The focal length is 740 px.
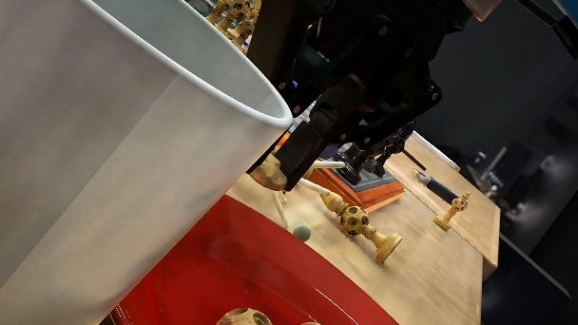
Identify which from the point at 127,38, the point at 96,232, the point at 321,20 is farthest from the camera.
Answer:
the point at 321,20

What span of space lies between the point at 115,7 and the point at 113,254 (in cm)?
9.4

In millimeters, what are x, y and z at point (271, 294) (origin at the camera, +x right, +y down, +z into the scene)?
(-10, 73, 409)

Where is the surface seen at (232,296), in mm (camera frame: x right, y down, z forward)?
(-28, 67, 369)

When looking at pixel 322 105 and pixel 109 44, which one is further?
pixel 322 105

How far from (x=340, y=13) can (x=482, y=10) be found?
0.070 m

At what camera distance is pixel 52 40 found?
0.138 meters

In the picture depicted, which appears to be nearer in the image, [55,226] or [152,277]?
[55,226]

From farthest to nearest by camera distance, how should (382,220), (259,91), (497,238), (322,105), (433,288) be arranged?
(497,238) > (382,220) > (433,288) > (322,105) > (259,91)

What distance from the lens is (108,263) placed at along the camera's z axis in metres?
0.168

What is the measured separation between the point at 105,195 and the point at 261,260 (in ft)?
0.876

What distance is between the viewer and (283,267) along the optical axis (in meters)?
0.425

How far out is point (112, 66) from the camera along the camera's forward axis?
140 millimetres

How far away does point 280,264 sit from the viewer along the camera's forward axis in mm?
425

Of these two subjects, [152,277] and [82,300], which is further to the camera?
[152,277]

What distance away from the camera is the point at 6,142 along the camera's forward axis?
0.474ft

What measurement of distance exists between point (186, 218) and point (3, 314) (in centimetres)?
4.6

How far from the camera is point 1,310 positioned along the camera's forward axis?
162mm

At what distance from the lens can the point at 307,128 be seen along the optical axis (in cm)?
40.9

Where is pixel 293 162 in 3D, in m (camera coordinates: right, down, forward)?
(0.002, 0.000, 0.407)

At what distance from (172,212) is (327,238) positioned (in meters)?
0.454

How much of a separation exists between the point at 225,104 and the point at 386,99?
0.289 meters

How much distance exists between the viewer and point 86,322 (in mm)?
184
